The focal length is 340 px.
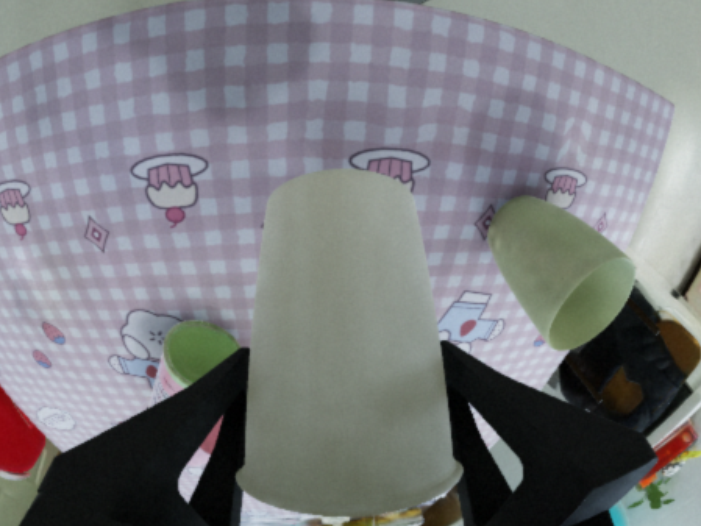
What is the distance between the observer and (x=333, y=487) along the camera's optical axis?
0.064m

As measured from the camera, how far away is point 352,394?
0.072 m

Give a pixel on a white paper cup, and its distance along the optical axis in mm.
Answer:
(339, 405), 71 mm

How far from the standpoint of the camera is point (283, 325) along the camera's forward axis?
8.3cm

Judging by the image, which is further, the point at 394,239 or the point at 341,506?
the point at 394,239

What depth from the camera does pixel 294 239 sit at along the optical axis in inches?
3.58

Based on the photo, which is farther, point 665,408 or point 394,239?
point 665,408

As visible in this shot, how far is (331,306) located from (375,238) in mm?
22

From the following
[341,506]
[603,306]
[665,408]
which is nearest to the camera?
[341,506]

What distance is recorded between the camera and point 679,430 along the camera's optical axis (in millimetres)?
655

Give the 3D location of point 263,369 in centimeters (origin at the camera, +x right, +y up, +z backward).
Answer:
(-2.3, -2.8, -8.3)

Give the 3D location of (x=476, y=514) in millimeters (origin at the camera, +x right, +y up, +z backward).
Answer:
(36, -71, -73)

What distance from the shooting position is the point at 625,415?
72.5 centimetres

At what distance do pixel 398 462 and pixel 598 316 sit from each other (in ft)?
0.735

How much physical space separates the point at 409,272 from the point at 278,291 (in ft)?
0.116

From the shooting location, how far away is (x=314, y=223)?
9.0cm

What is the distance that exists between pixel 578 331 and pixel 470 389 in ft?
0.625

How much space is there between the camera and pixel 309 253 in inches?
3.44
